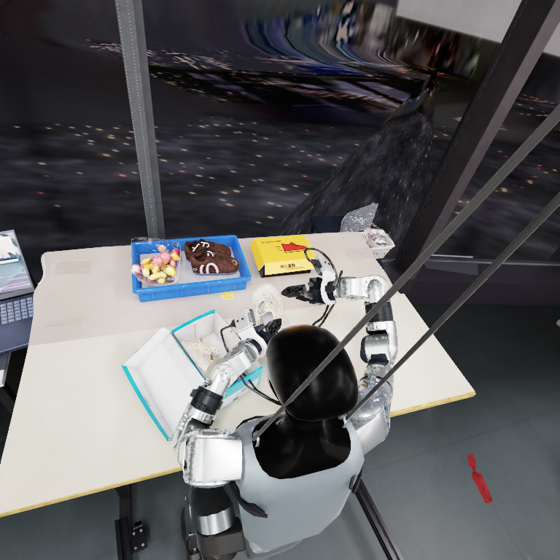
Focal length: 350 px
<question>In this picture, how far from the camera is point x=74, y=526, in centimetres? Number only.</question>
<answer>129</answer>
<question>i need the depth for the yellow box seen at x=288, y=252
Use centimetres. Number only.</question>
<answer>127</answer>
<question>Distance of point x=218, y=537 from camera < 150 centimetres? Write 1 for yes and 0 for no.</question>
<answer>1</answer>
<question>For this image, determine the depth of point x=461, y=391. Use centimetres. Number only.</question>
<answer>103</answer>
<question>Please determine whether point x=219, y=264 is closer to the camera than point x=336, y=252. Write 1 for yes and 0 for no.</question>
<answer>1</answer>
